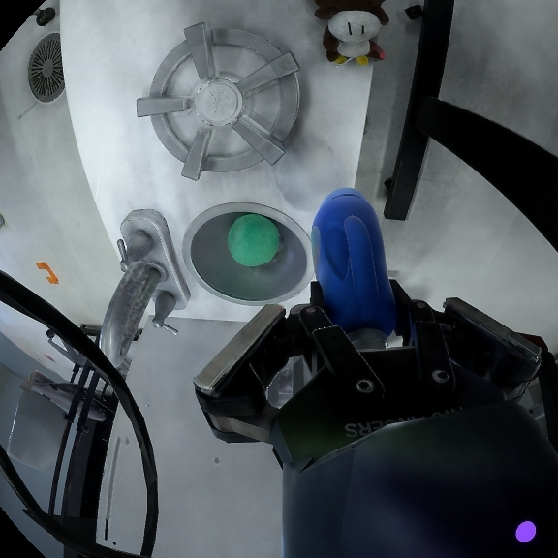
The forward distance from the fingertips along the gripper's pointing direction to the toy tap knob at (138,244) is 8 centimetres.
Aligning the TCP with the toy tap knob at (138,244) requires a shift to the left.
